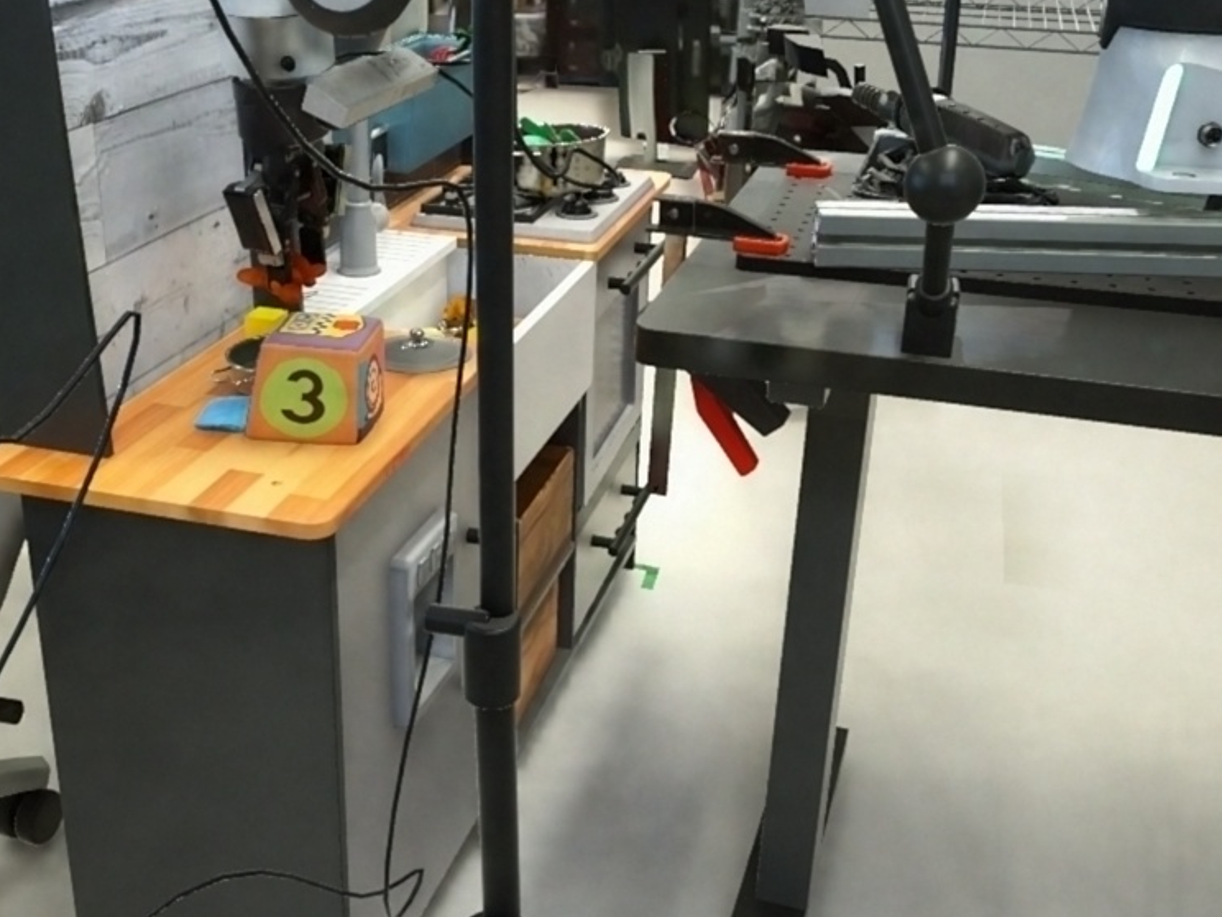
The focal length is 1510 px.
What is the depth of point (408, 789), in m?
1.344
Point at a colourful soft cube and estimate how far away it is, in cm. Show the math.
Location: (329, 377)
Edges: (287, 442), (297, 312)
Size in pixels = √((297 − 287)² + (442 − 312)²) = 130 px
Actual size ≈ 10.7 cm
Distance from the camera = focal length × actual size / size in pixels = 1510 × 10.7 / 130 = 124.3 cm
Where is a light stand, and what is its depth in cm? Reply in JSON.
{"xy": [493, 641], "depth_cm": 79.3}
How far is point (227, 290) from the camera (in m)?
1.391
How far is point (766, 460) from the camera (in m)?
2.550
